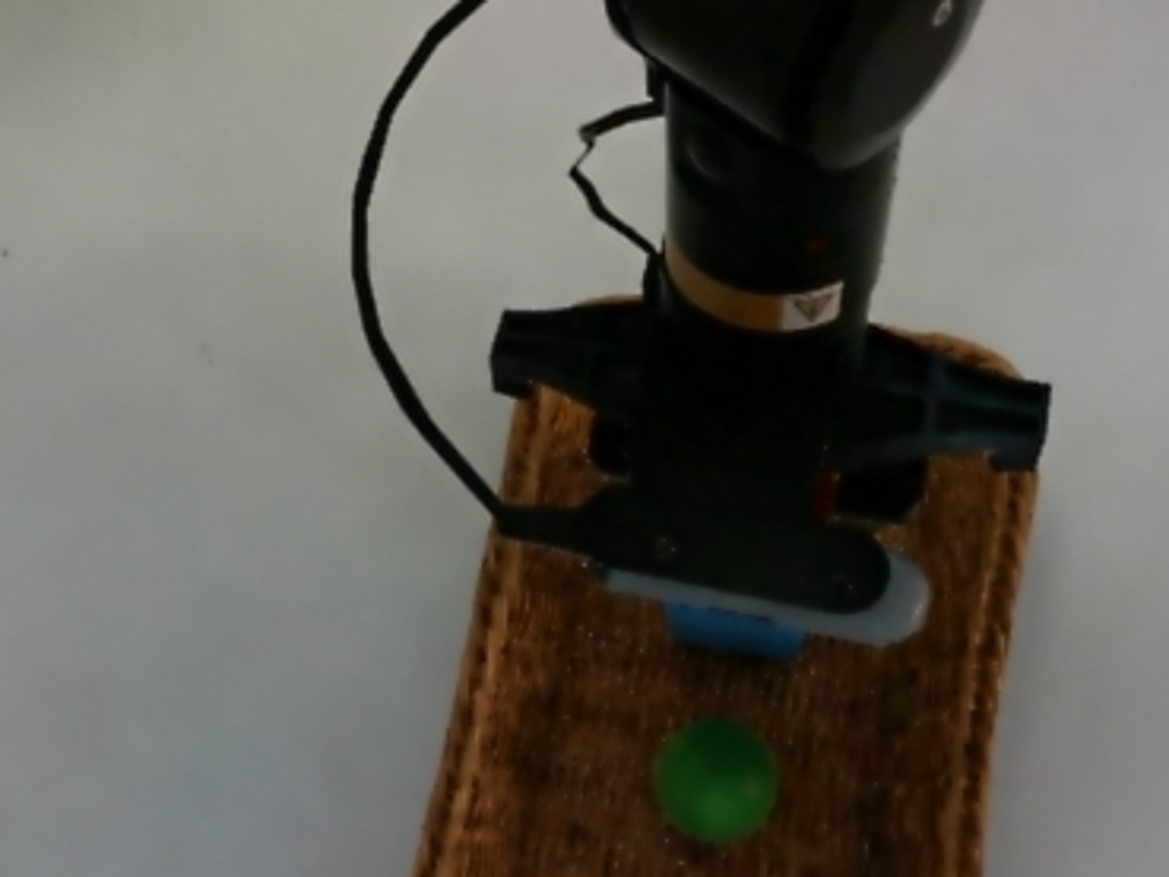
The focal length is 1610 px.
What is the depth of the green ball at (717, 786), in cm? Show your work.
Real size ≈ 4.3 cm
Endpoints: (717, 719), (717, 841)
Apparent size = 841 - 719 = 122 px
Depth = focal length × real size / apparent size = 1610 × 4.3 / 122 = 56.7 cm
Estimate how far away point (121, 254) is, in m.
0.74
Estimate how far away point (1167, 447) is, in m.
0.65
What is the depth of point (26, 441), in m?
0.71
